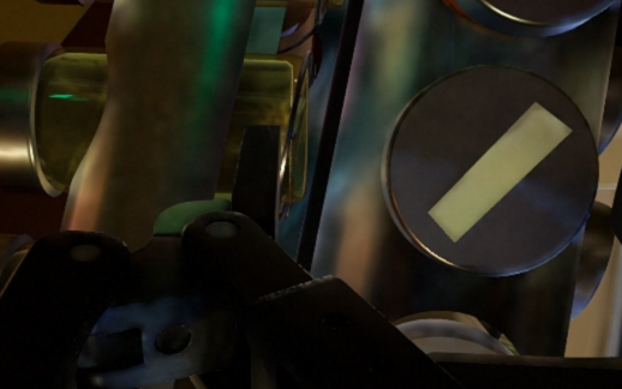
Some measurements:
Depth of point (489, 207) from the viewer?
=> The camera sees point (489, 207) at a depth of 17.2 cm.
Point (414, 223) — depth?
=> The camera is separated from point (414, 223) by 17.3 cm.
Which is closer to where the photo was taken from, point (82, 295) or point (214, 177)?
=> Looking at point (82, 295) and point (214, 177), what sits nearer the lens is point (82, 295).
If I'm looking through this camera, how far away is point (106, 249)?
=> Point (106, 249) lies at roughly 11.1 cm from the camera.
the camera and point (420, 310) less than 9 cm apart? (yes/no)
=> No.
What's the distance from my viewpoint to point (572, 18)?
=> Point (572, 18) has a depth from the camera of 17.8 cm.
